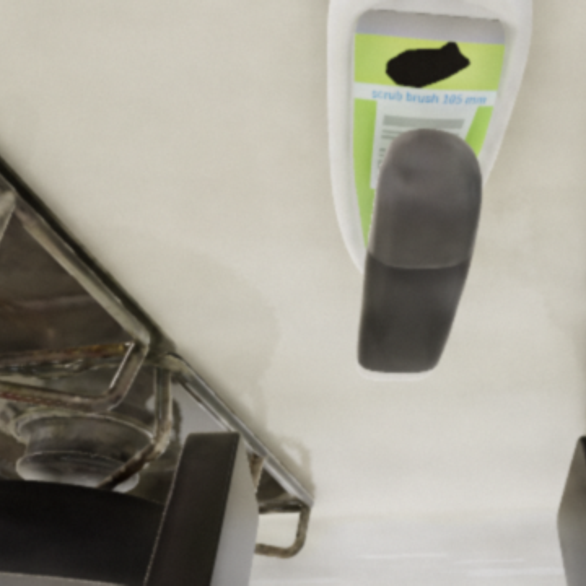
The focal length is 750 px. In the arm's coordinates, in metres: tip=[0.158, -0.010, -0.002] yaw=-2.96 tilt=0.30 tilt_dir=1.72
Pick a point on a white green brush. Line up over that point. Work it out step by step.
White green brush: at (388, 82)
Where the gripper would land: (404, 238)
Gap right in the picture ≈ -0.003 m
Gap up in the picture ≈ 0.000 m
Picture right, in the arm's axes = (cos(yaw), sin(yaw)) = (cos(-2.96), sin(-2.96)) = (-0.984, -0.181)
Picture up, in the arm's axes = (-sin(yaw), cos(yaw)) = (0.181, -0.984)
Move = gap right * picture right + gap up * picture up = -0.003 * (-0.984, -0.181) + 0.000 * (0.181, -0.984) = (0.003, 0.001) m
Goal = tip + move = (0.158, -0.010) + (0.003, 0.001) = (0.161, -0.009) m
Length of the move = sqrt(0.003^2 + 0.001^2) = 0.003 m
Lined up before the move (within 0.02 m)? 0.003 < 0.02, so yes
